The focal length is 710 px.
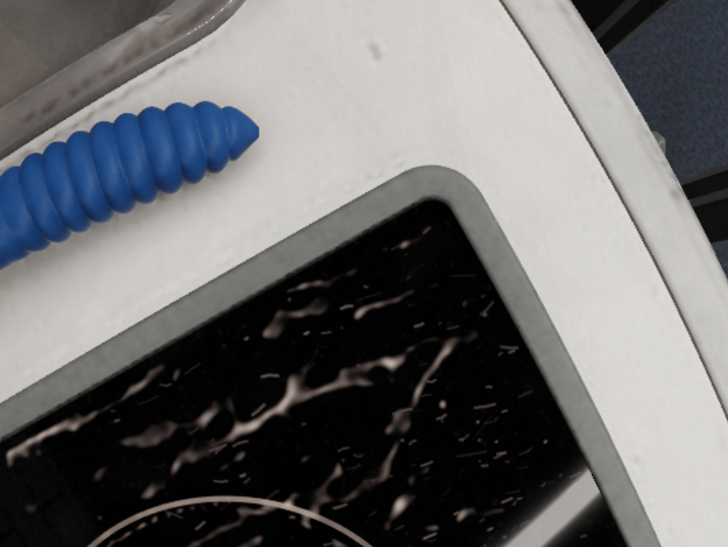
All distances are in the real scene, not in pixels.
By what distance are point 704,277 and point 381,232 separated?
84mm

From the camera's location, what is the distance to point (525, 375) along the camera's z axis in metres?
0.16

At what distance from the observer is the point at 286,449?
0.15m

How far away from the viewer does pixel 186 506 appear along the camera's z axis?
0.15m

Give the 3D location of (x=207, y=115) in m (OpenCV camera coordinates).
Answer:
(-0.033, -0.033, 0.144)

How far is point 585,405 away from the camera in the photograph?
0.16 metres

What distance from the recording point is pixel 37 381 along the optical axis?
0.15 metres

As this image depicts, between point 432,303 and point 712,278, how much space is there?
0.07m

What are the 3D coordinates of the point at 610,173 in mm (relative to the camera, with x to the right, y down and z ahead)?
(60, -24, 166)

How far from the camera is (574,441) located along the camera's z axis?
0.16m

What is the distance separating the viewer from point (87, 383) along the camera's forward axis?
150mm

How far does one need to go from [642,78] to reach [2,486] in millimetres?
1056

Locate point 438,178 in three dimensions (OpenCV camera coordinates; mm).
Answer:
(17, -21, 158)

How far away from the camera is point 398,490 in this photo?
152 mm

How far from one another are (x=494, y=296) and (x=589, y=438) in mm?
41

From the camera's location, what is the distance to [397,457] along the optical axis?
0.500 feet

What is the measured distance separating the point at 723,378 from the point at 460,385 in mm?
72

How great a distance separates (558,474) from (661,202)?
0.07m
